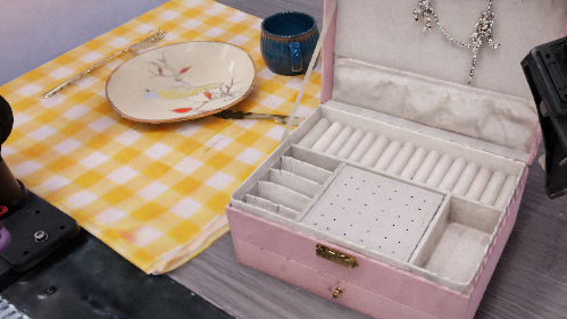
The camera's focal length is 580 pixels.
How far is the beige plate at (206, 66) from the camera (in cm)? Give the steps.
True span ≈ 19.5 cm
Edge pixels: (105, 94), (255, 69)
Span in pixels = √((255 − 105)² + (94 − 69)²) = 152 px
Distance = focal length × true span / span in pixels = 580 × 19.5 / 152 = 74.4 cm
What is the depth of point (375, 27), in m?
0.570
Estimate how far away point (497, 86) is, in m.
0.543
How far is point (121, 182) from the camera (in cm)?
65.1
